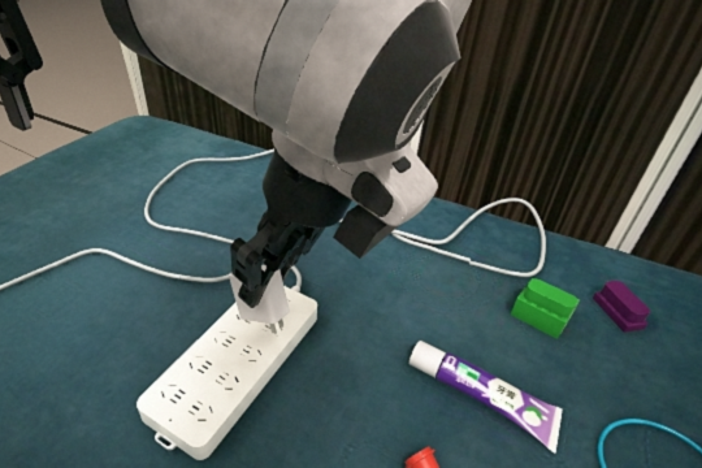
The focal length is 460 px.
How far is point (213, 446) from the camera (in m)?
0.459
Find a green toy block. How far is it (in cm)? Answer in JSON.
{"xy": [550, 304], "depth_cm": 57.5}
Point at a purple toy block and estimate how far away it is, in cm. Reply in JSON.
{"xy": [623, 307], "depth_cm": 59.7}
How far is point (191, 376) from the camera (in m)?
0.501
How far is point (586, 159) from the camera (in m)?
1.015
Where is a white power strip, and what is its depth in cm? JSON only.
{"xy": [185, 391], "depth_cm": 48.6}
